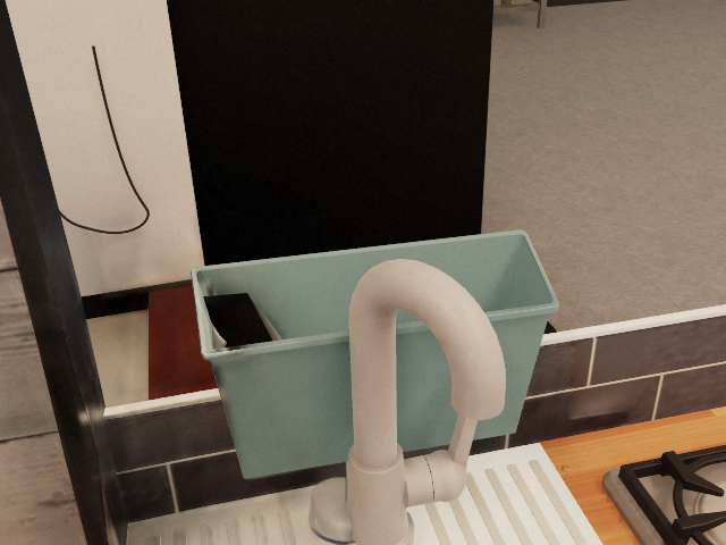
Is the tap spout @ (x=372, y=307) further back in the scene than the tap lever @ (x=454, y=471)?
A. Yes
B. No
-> B.
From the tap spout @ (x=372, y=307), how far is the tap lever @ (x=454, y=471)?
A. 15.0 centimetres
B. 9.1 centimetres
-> A.
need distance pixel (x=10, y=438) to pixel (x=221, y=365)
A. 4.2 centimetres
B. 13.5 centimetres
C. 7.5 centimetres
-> B.
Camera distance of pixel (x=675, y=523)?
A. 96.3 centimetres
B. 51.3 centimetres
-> B.
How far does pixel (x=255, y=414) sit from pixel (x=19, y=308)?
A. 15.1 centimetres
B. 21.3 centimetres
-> A.
